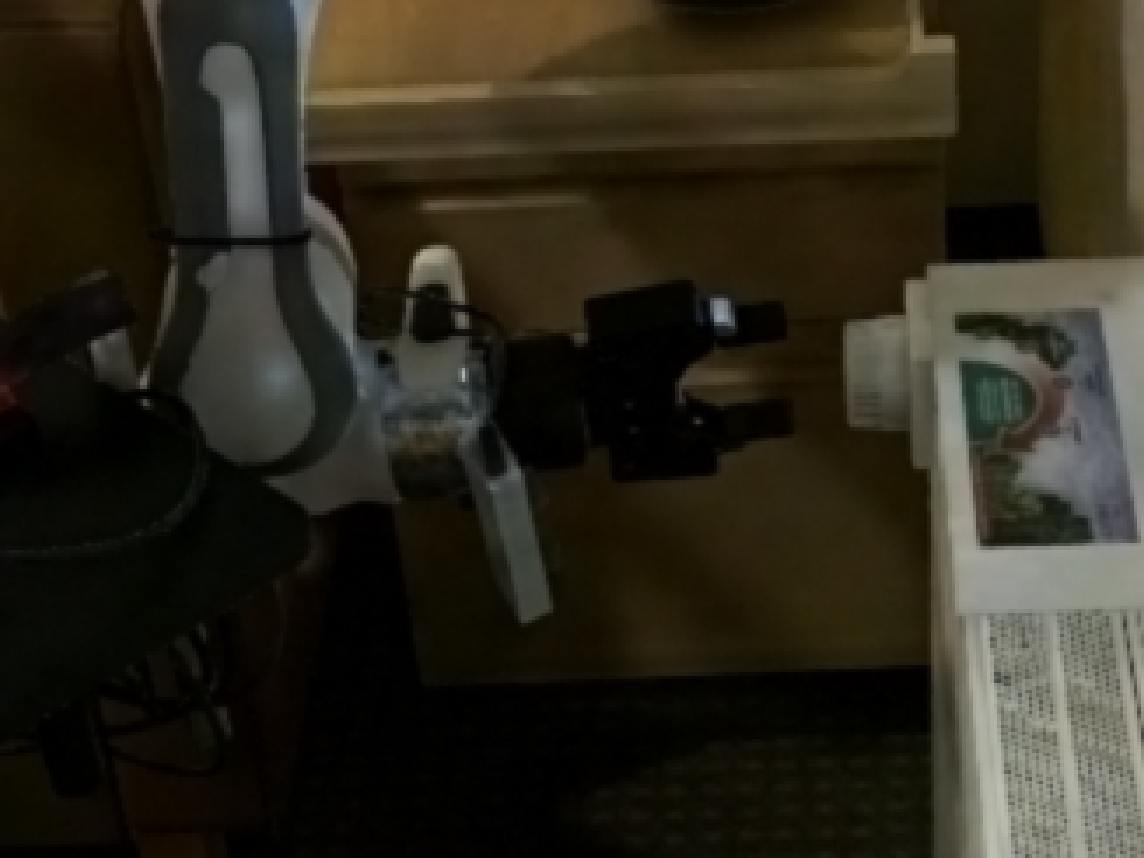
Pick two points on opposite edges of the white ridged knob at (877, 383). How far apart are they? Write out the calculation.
Actual span ≈ 5.9 cm
Edges: (875, 319), (880, 430)
Span in the image = √((880 - 875)² + (430 - 319)²) = 111 px
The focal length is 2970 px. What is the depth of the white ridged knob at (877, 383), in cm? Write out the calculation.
Distance = focal length · actual span / span in the image = 2970 · 5.9 / 111 = 157.9 cm
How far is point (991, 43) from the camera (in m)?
2.500
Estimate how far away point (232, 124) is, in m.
1.374
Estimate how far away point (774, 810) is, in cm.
218.0
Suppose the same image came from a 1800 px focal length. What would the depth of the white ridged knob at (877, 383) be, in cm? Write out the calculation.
Distance = focal length · actual span / span in the image = 1800 · 5.9 / 111 = 95.7 cm
